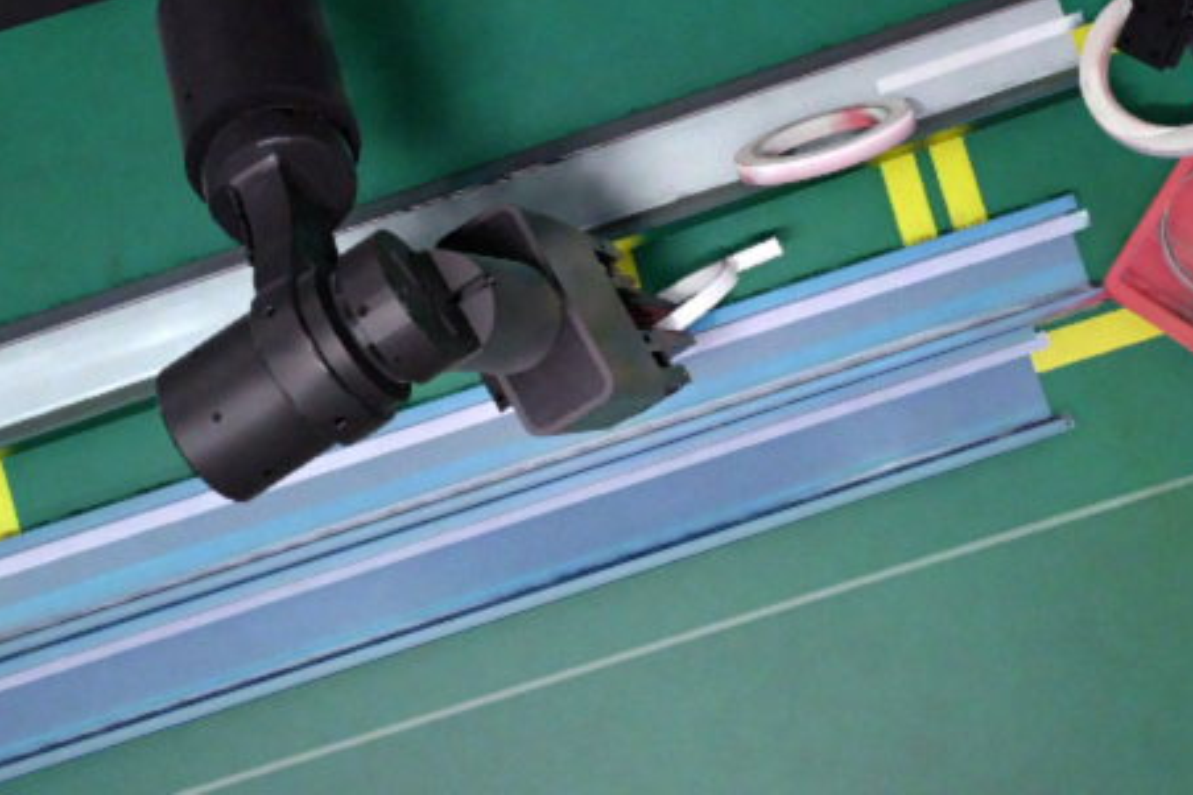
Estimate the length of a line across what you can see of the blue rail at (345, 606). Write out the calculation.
Real size: about 6.2 cm
Edge pixels: (329, 554), (365, 665)
Size in pixels = sqrt((365 - 329)^2 + (665 - 554)^2) = 117 px
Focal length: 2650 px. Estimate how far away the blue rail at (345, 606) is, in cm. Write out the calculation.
Depth = focal length * real size / size in pixels = 2650 * 6.2 / 117 = 140.4 cm
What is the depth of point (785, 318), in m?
1.492
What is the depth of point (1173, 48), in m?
1.216
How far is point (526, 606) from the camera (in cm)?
142.9
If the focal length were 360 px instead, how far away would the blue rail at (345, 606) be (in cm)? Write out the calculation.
Depth = focal length * real size / size in pixels = 360 * 6.2 / 117 = 19.1 cm
